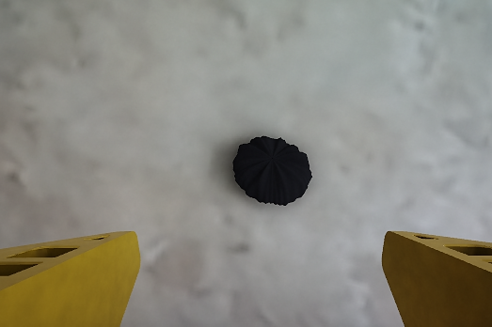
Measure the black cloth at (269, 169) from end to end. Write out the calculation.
Real span ≈ 5.6 cm
Opposite edges: (238, 152), (305, 189)
Span in pixels = √((305 − 238)² + (189 − 152)²) = 77 px
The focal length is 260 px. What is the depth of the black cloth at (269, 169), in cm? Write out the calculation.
Distance from the camera = focal length × real span / span in pixels = 260 × 5.6 / 77 = 18.9 cm
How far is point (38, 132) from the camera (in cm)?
20.8
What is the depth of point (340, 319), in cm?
20.5
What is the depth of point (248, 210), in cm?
20.7
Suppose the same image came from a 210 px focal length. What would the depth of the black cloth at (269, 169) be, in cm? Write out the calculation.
Distance from the camera = focal length × real span / span in pixels = 210 × 5.6 / 77 = 15.3 cm
